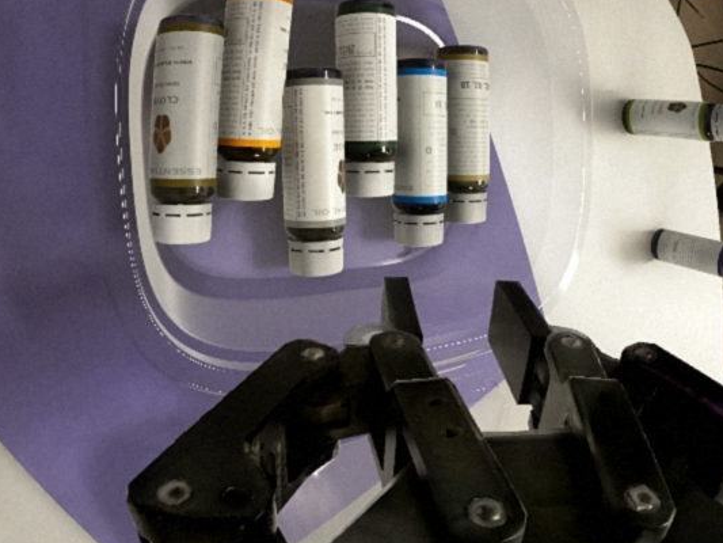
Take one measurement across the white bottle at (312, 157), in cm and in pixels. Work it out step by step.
True size ≈ 6.4 cm
Edges: (311, 66), (314, 241)
Size in the image = √((314 - 311)² + (241 - 66)²) = 175 px
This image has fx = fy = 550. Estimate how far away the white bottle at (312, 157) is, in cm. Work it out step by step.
Depth = focal length · true size / size in the image = 550 · 6.4 / 175 = 20.1 cm
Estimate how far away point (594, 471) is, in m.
0.08
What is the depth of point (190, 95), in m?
0.16
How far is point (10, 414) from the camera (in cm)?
18.4
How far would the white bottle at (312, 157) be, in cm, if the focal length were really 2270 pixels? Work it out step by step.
Depth = focal length · true size / size in the image = 2270 · 6.4 / 175 = 83.0 cm
